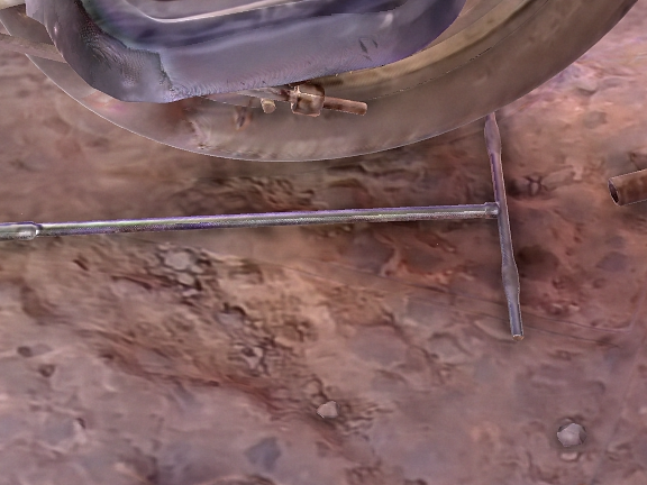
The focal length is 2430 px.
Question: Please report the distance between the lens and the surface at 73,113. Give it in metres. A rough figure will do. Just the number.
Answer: 1.3

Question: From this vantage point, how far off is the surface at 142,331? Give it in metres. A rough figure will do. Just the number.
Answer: 1.2

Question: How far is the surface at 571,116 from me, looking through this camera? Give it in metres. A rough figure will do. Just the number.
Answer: 1.3

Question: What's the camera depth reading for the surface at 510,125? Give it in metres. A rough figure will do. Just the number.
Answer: 1.3

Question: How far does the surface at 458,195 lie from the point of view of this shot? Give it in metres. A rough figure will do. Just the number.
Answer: 1.3

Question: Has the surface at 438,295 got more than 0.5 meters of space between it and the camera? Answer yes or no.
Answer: yes

